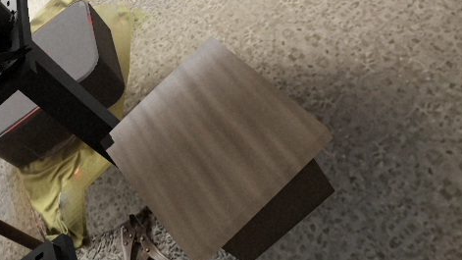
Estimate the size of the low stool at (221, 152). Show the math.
Physical span ≈ 28.3 cm
Endpoints: (158, 85), (291, 228)
Span in pixels = √((291 − 158)² + (228 − 85)²) = 195 px
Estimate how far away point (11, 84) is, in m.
0.513
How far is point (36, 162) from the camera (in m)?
0.970
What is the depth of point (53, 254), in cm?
35.0
